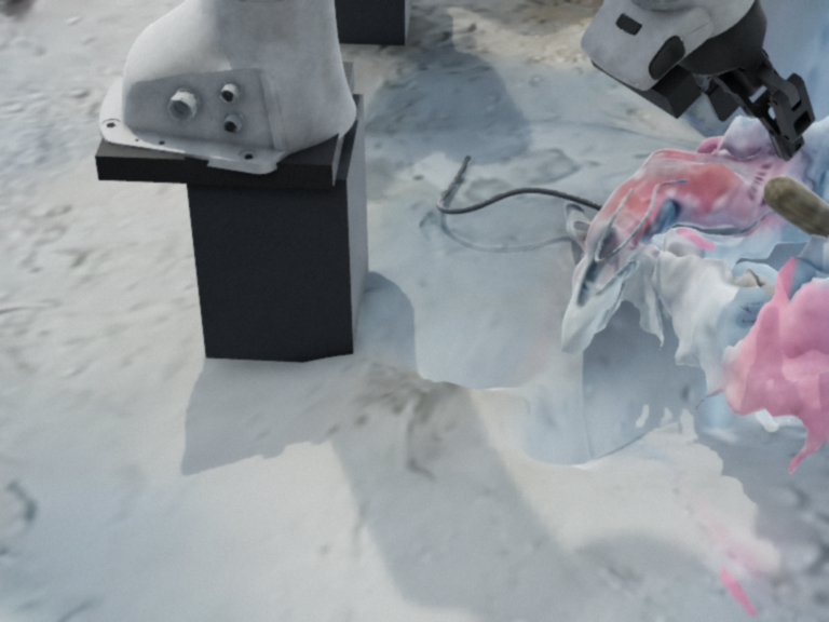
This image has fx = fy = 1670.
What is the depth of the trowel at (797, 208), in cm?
137.0
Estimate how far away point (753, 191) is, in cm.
158.4
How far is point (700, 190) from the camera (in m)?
1.596
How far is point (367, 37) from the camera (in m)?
1.999
